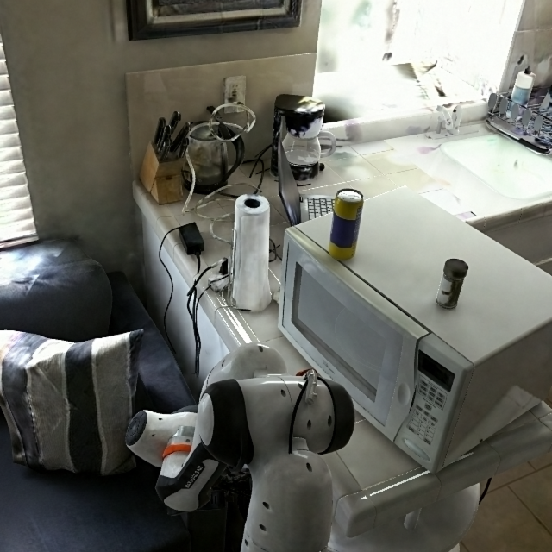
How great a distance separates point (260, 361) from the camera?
100.1 centimetres

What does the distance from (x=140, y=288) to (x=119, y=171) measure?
49.3 centimetres

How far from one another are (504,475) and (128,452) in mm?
1432

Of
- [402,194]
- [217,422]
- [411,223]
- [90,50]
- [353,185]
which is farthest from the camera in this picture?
[353,185]

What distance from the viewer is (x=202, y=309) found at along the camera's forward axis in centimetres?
195.0

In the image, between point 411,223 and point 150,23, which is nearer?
point 411,223

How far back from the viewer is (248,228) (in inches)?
65.18

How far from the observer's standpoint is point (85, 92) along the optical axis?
80.24 inches

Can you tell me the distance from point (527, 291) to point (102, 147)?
53.46 inches

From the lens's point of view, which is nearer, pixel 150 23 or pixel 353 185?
pixel 150 23

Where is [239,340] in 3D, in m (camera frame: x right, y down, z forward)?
(-0.089, 0.156, 1.688)

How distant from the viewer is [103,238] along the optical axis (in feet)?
7.721

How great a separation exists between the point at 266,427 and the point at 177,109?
4.971 feet

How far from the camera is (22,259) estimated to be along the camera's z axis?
83.70 inches

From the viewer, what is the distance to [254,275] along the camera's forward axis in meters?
1.727

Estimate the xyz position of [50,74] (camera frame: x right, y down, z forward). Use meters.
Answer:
(-0.635, -0.567, 1.963)

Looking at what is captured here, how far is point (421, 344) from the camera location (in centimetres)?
127.7
